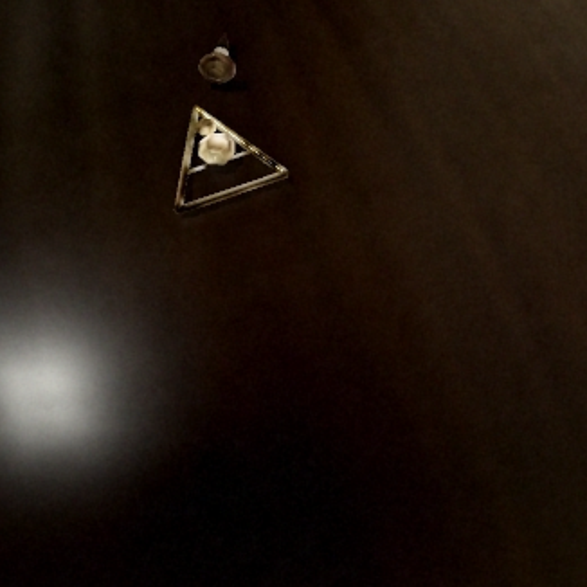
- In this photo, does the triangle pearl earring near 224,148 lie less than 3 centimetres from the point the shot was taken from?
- no
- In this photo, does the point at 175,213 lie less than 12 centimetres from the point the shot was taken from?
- yes
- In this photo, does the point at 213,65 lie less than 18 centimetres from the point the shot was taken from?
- yes
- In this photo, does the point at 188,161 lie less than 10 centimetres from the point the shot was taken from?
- yes
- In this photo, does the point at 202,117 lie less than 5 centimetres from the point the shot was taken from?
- no
